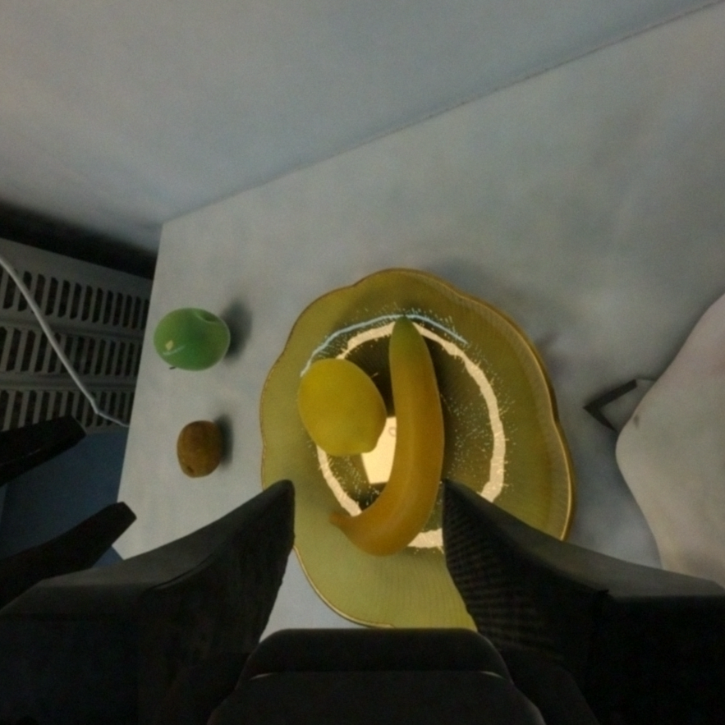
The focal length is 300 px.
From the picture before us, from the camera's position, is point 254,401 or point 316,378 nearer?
point 316,378

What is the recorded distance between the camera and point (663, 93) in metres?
0.168

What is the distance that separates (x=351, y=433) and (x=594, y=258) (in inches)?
7.60

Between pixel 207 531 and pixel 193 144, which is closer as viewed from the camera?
pixel 207 531

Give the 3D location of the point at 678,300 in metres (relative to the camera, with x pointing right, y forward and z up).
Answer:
(0.174, 0.159, 0.035)

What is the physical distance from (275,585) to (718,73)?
322 mm

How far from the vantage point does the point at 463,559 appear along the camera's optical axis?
0.082m

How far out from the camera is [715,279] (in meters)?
0.152

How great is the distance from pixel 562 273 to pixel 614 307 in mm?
37

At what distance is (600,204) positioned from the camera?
0.596ft

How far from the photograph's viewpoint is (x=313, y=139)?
0.304 m

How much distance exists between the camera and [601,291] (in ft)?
0.586

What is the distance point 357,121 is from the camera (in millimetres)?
275

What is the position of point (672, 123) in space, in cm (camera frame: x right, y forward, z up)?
(18.0, 16.5, 14.0)

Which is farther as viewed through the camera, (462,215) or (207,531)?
(462,215)

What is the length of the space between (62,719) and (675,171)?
29.1 cm

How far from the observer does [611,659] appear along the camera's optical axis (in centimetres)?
3.7
